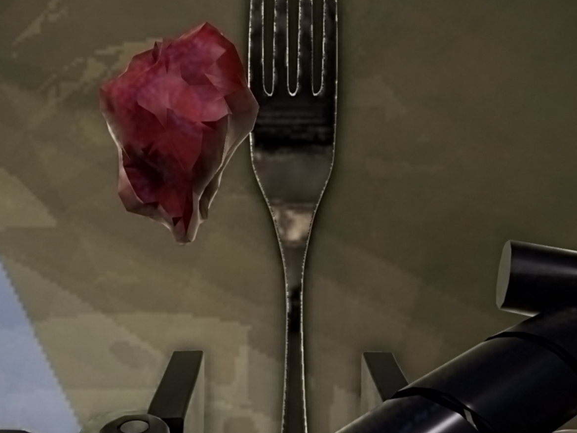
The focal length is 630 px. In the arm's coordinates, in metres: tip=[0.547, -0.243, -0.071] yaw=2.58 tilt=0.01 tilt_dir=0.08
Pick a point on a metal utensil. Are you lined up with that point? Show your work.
Metal utensil: pixel (283, 136)
Spot straight below the gripper: (280, 369)
Offset right in the image ≈ 0.000 m
Offset up in the image ≈ 0.060 m
Image right, in the arm's axes = (cos(yaw), sin(yaw)) = (cos(2.58), sin(2.58)) = (-0.846, 0.533)
Image up, in the arm's axes = (-sin(yaw), cos(yaw)) = (-0.533, -0.846)
Move = offset right * image right + offset up * image up = 0.000 * (-0.846, 0.533) + 0.060 * (-0.533, -0.846) = (-0.032, -0.051) m
Target = tip + move = (0.547, -0.243) + (-0.032, -0.051) = (0.515, -0.294) m
Length of the move = sqrt((-0.032)^2 + (-0.051)^2) = 0.060 m
Lined up (within 0.02 m)? 0.060 >= 0.02, so no
